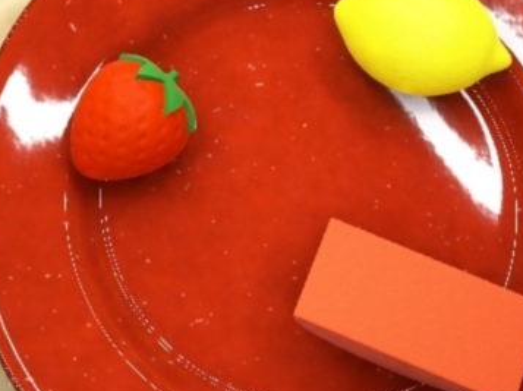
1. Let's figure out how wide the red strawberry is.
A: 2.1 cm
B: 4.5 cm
B
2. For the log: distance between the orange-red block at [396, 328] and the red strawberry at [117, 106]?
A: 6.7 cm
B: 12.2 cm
B
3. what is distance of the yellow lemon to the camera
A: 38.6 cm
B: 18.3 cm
A
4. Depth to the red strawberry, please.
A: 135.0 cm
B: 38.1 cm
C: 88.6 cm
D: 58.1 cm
B
